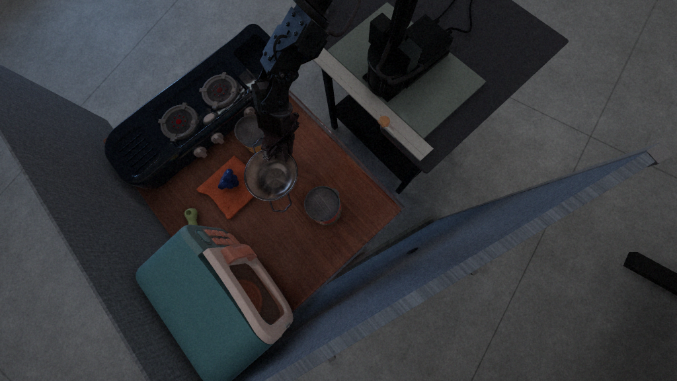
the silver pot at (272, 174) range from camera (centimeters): 47.6
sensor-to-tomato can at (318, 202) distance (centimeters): 46.3
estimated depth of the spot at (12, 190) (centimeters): 133.8
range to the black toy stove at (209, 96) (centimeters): 55.9
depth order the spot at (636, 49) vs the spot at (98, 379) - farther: spot at (636, 49)
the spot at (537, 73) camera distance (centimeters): 132.1
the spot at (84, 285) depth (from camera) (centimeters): 120.6
